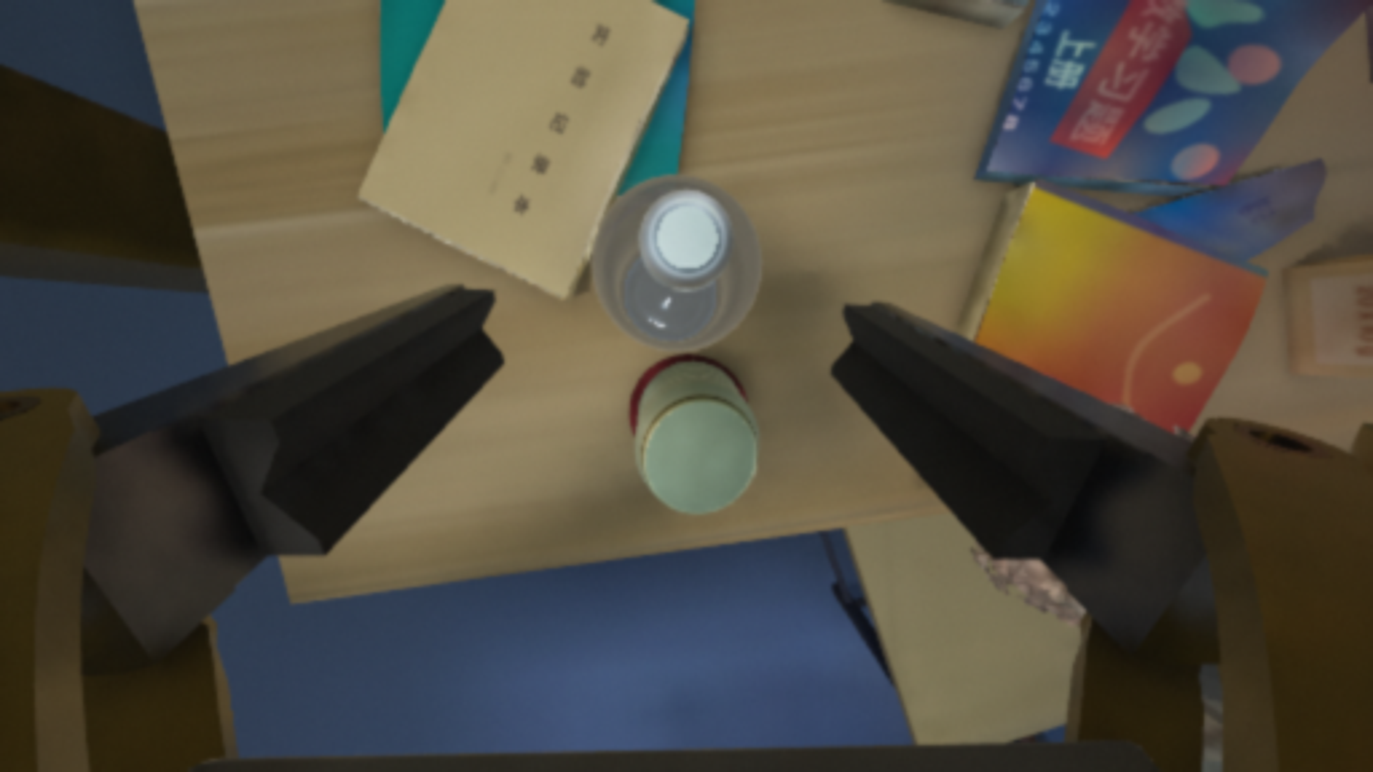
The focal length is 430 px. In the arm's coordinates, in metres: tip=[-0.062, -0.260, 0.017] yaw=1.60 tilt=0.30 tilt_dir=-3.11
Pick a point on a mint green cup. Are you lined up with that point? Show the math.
Mint green cup: pixel (722, 432)
Spot straight below the gripper: (670, 318)
Offset right in the image ≈ 0.029 m
Offset up in the image ≈ -0.056 m
Image right, in the arm's axes = (cos(yaw), sin(yaw)) = (cos(1.60), sin(1.60)) = (-0.029, 1.000)
Image up, in the arm's axes = (-sin(yaw), cos(yaw)) = (-1.000, -0.029)
Move = offset right * image right + offset up * image up = 0.029 * (-0.029, 1.000) + (-0.056) * (-1.000, -0.029) = (0.055, 0.031) m
New position = tip + move = (-0.062, -0.260) + (0.055, 0.031) = (-0.007, -0.229) m
Distance to move = sqrt(0.055^2 + 0.031^2) = 0.063 m
Lined up (within 0.02 m)? 0.063 >= 0.02, so no
